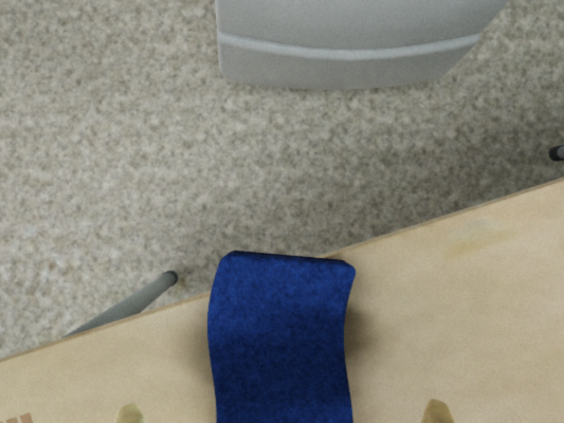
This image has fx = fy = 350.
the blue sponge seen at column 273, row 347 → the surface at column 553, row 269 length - 155 mm.
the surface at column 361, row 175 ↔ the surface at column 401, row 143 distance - 93 mm.
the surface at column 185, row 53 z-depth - 641 mm.
